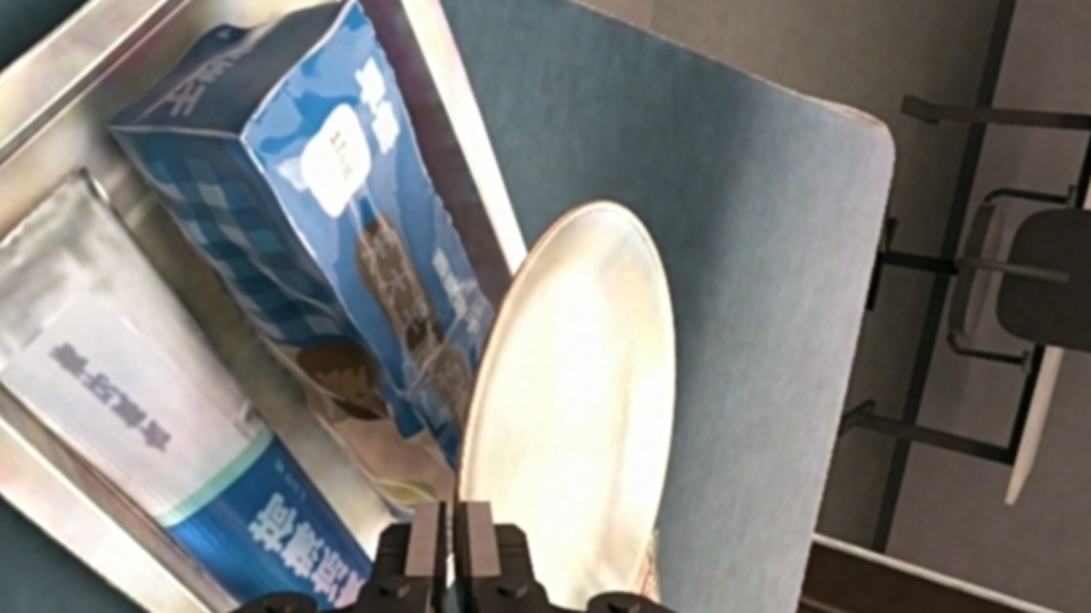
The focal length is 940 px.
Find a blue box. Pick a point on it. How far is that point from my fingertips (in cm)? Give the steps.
Where the fingertips would meet: pixel (453, 556), depth ≈ 19.8 cm
Blue box: pixel (336, 279), depth ≈ 22.3 cm
Forward = object depth − fingertip depth = 22.3 − 19.8 = 2.5 cm
Right of the fingertips ≈ -2.8 cm
Down from the fingertips ≈ -6.0 cm
Total distance = √(forward² + right² + down²) = √(2.5² + (-2.8)² + (-6.0)²) = 7.1 cm
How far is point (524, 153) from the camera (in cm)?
37.2
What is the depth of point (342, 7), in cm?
21.4
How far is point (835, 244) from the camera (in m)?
0.773
